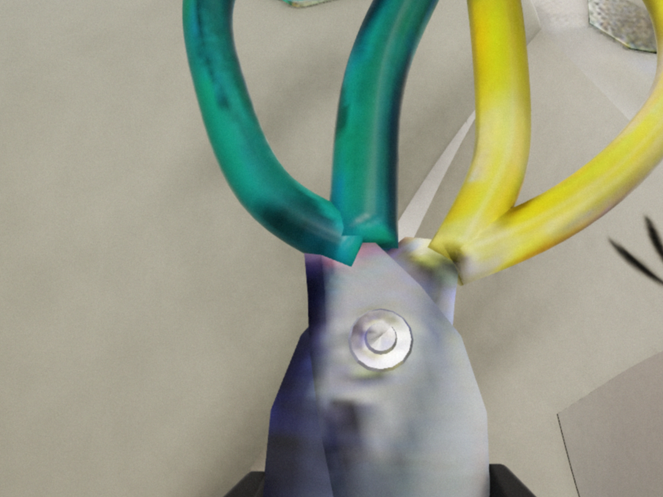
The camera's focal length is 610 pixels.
Am I to the right of the point at column 270, row 54, meaning I should slide left? Answer in JSON.
Answer:
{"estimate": true}
how far is the point at column 270, row 54 in front of gripper along the direction its pointing
Report lengths in m. A rough figure will do. Answer in JSON.
Answer:
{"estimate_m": 0.16}
vertical gripper-frame offset to the point at column 270, row 54 in m? A rough figure will do. Answer in JSON. Use signs: + is up.
Answer:
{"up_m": 0.06}
